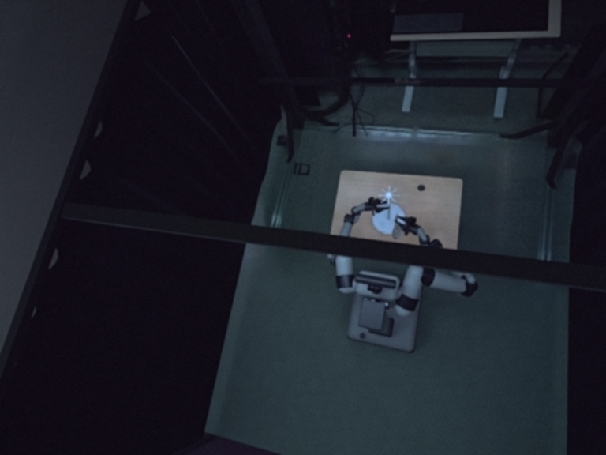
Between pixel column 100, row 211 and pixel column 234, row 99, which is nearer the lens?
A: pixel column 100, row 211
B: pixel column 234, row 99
A
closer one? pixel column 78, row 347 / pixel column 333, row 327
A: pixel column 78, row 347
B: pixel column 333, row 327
A
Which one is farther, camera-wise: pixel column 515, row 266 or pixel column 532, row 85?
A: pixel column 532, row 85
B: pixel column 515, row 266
A
